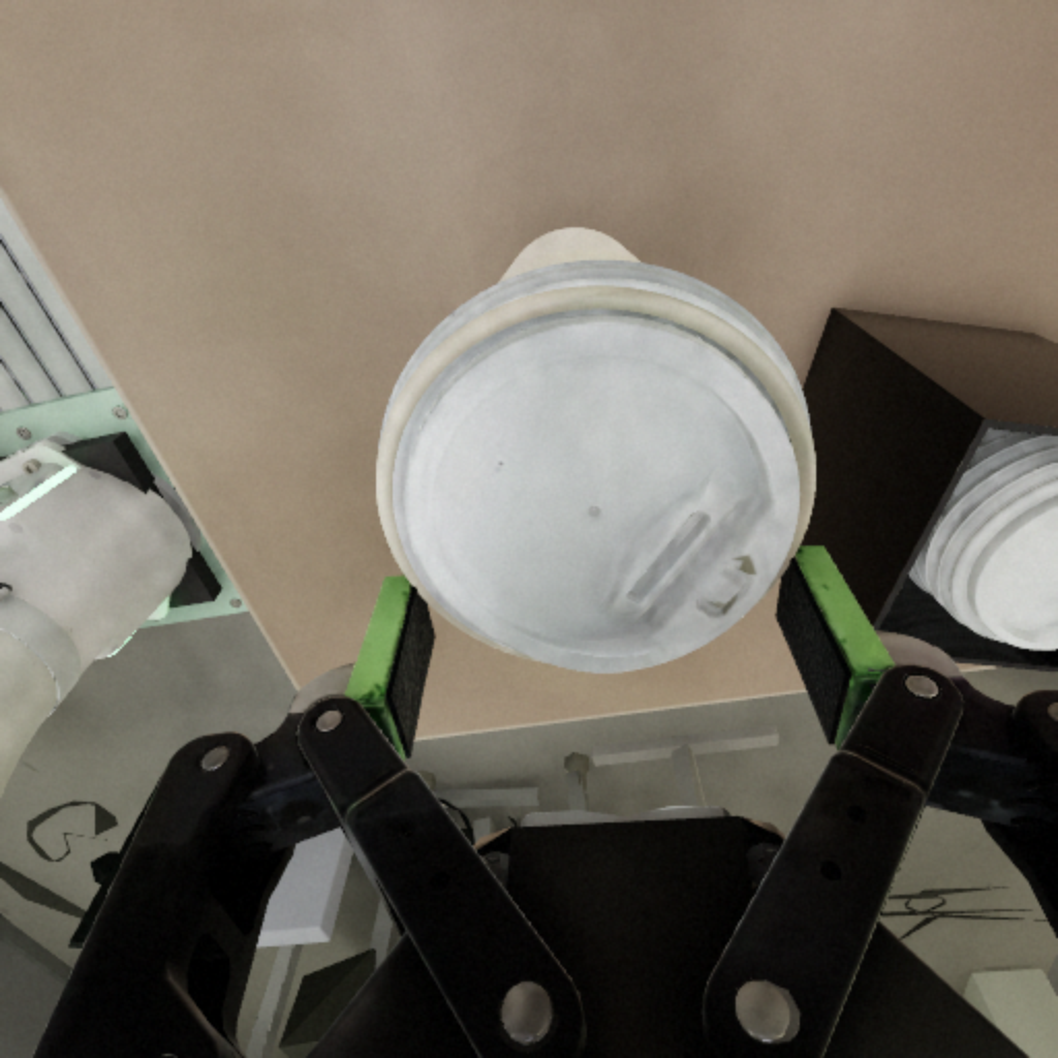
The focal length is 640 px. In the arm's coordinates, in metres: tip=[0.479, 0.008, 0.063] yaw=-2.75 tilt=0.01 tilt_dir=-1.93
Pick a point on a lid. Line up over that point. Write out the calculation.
Lid: at (1017, 472)
Going straight down, the gripper lands at: (576, 370)
Error right in the picture ≈ 0.166 m
Error up in the picture ≈ -0.041 m
Picture right, in the arm's axes = (cos(yaw), sin(yaw)) = (cos(-2.75), sin(-2.75)) = (-0.924, -0.382)
Picture up, in the arm's axes = (-sin(yaw), cos(yaw)) = (0.382, -0.924)
Move = error right × picture right + error up × picture up = 0.166 × (-0.924, -0.382) + (-0.041) × (0.382, -0.924) = (-0.169, -0.026) m
Target = tip + move = (0.479, 0.008) + (-0.169, -0.026) = (0.310, -0.018) m
Length of the move = √((-0.169)² + (-0.026)²) = 0.171 m
Lined up to begin with (within 0.02 m)? 0.171 ≥ 0.02, so no
